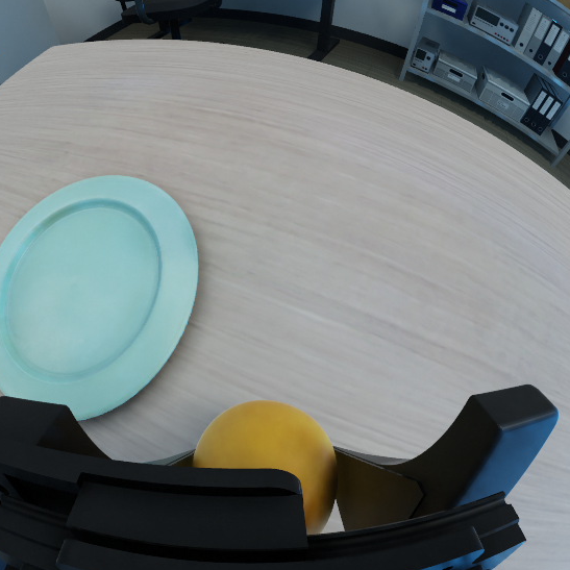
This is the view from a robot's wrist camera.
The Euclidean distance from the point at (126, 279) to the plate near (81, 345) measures 68mm.
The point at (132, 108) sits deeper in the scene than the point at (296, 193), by 55mm.
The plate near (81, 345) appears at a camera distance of 219mm.
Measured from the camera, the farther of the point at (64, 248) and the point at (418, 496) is the point at (64, 248).
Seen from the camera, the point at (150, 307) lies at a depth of 237mm.
